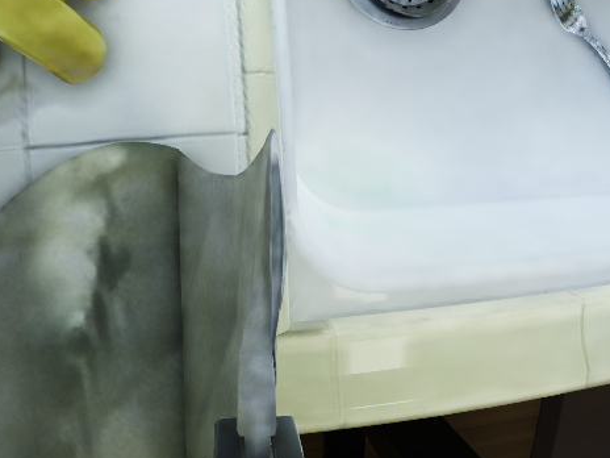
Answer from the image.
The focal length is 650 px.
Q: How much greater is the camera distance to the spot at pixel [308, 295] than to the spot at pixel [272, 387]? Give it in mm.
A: about 219 millimeters
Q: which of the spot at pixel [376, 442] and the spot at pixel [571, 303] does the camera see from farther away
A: the spot at pixel [376, 442]
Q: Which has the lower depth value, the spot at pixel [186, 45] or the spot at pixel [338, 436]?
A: the spot at pixel [186, 45]
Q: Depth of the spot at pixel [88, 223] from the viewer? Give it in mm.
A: about 308 millimeters
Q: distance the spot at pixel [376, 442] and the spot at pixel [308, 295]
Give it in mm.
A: about 541 millimeters
